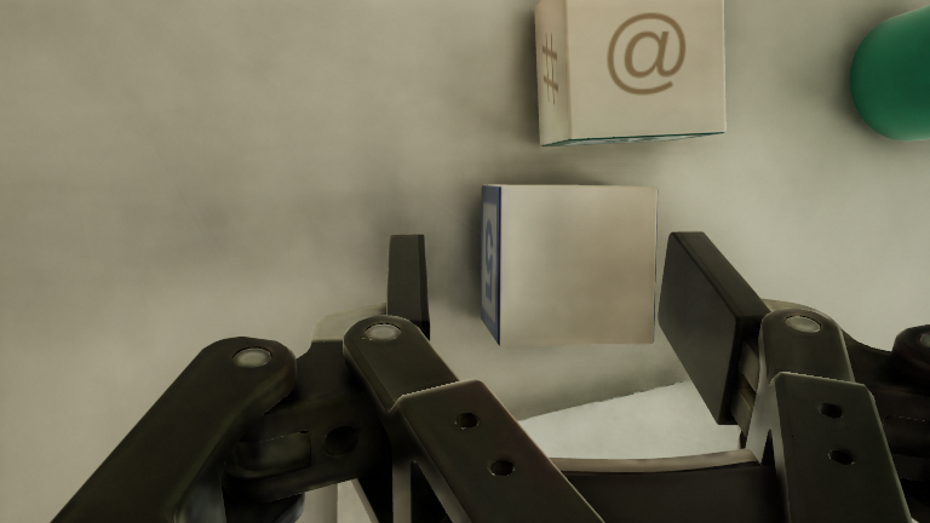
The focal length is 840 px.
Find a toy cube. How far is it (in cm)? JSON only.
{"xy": [589, 256], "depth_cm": 15.6}
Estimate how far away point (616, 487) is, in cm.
9.8
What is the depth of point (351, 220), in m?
0.182
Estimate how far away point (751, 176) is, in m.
0.189
